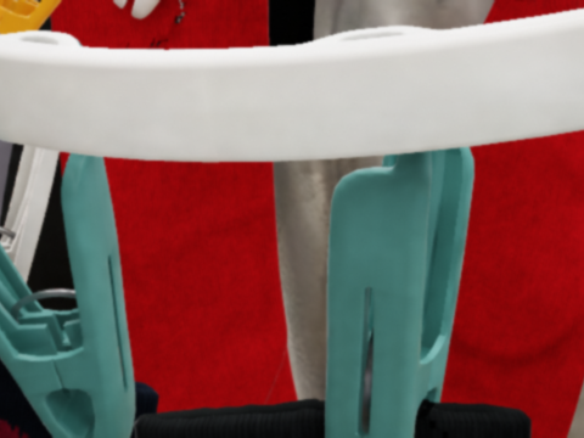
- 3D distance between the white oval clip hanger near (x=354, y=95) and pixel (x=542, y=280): 14.9 in.
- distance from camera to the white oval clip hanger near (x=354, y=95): 10.9 in.
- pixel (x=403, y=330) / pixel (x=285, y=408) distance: 1.3 in.
